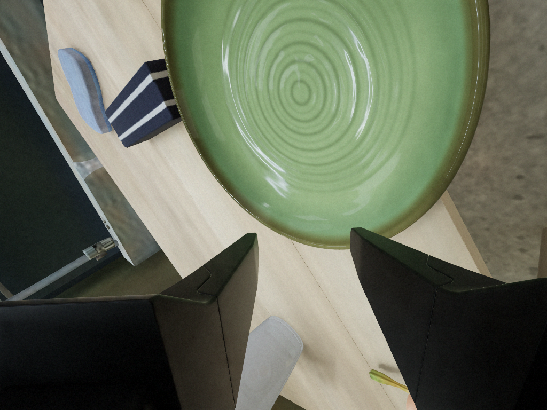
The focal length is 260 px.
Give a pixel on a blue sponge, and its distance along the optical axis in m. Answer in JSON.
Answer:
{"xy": [87, 80], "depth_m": 0.373}

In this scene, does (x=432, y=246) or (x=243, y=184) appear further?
(x=243, y=184)

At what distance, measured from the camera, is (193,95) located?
0.21 meters

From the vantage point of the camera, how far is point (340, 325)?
0.962 feet

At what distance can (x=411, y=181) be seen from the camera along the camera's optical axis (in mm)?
137

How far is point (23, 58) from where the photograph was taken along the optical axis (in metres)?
0.65

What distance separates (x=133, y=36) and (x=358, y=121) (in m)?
0.26

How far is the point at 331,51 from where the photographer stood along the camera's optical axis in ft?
0.48

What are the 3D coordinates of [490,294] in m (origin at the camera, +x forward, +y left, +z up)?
(0.044, -0.036, -0.015)

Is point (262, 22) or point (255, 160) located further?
point (255, 160)

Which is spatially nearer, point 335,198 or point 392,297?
point 392,297

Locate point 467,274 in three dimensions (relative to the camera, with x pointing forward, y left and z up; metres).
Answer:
(0.061, -0.045, -0.016)

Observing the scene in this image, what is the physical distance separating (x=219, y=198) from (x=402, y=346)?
0.908 feet

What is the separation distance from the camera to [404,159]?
0.463 feet

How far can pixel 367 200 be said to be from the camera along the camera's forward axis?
16.7 cm

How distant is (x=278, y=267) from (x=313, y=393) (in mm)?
286

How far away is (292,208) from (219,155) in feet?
0.26

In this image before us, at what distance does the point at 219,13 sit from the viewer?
17.3cm
